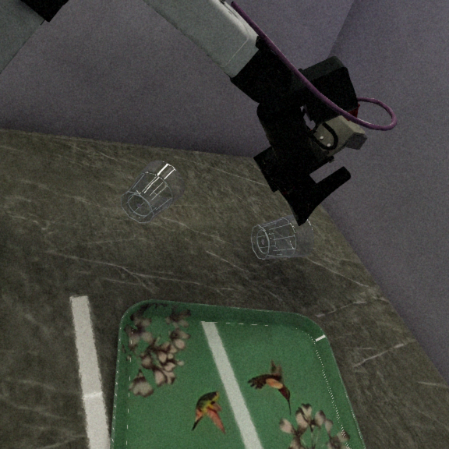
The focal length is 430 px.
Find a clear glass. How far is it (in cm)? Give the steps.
Location: (269, 238)
Edge pixels: (251, 240), (314, 233)
Size in the image = sqrt((314 - 251)^2 + (240 - 233)^2) = 63 px
True size ≈ 11.5 cm
Distance = focal length * true size / size in the image = 430 * 11.5 / 63 = 78.5 cm
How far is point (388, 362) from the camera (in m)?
0.696
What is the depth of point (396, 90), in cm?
81.9
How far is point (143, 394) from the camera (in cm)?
50.5
